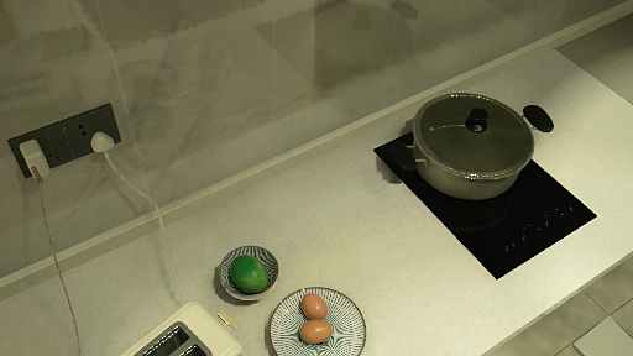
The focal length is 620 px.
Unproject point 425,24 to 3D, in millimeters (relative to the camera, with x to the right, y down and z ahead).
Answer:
(246, -346, 1399)

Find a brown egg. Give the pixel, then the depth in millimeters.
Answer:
(318, 335), 1125 millimeters

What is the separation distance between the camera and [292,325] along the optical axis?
117.3cm

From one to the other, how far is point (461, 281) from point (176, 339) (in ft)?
1.907

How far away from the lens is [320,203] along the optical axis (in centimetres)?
138.4

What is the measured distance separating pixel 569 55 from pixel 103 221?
1337 mm

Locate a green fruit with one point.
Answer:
(246, 279)

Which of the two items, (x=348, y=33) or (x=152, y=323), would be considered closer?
(x=152, y=323)

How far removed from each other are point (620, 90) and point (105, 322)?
4.629 ft

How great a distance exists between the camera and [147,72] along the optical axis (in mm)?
1052

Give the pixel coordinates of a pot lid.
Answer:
(496,139)

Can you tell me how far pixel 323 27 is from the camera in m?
1.221

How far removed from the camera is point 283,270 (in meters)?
1.267

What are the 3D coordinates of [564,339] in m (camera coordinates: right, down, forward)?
(0.848, 0.552, 2.128)

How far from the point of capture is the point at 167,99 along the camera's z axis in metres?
1.117

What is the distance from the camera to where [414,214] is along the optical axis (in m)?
1.374

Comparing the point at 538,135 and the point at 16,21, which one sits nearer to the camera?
the point at 16,21

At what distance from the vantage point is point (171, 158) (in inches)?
48.23

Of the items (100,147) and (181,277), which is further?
(181,277)

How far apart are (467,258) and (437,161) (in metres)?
0.217
